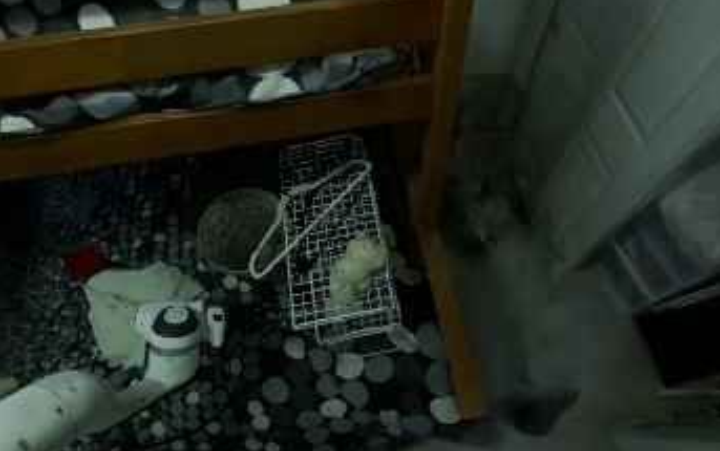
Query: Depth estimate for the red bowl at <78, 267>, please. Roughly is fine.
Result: 5 feet.
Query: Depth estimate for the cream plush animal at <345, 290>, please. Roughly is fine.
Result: 3 feet.
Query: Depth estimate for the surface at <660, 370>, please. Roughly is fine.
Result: 5 feet.
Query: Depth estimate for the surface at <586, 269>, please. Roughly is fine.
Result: 7 feet.
